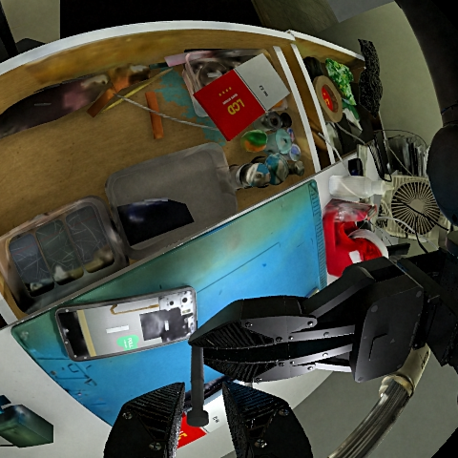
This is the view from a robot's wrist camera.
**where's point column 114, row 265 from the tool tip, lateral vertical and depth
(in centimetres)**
11.9 cm to the left / 7.8 cm up / 15.8 cm forward

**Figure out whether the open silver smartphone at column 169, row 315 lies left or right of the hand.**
left

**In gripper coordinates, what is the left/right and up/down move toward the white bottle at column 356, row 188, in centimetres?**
25.5 cm to the right / 19.4 cm up

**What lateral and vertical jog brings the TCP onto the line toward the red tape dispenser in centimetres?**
24.2 cm to the right / 12.1 cm up

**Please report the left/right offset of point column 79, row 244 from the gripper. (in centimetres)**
15.4 cm to the left

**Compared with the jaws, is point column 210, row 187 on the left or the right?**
right

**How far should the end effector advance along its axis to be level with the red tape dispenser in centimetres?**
18.3 cm

